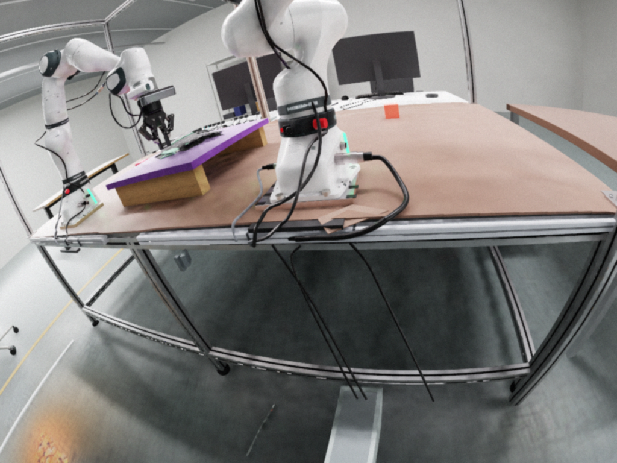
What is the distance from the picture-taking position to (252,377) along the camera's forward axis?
39.16 inches

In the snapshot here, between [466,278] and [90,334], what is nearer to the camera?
[466,278]

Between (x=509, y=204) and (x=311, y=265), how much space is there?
1.235 meters

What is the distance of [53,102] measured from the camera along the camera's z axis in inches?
26.10

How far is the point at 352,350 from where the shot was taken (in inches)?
40.34

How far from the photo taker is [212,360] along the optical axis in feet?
3.156

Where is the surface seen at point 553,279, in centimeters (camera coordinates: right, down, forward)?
(125.0, 24.4, 98.7)

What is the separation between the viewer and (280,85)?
0.469 meters

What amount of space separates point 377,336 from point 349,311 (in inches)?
7.47

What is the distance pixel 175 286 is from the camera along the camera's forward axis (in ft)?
5.325

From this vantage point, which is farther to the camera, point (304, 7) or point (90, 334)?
point (90, 334)

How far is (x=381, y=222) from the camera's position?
399 mm

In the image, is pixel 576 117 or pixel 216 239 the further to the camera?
pixel 576 117

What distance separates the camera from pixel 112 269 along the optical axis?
78.07 inches

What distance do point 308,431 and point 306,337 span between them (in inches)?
16.81

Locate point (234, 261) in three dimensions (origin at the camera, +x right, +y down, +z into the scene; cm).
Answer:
(-48.5, 19.4, 173.2)

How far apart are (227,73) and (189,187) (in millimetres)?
1705
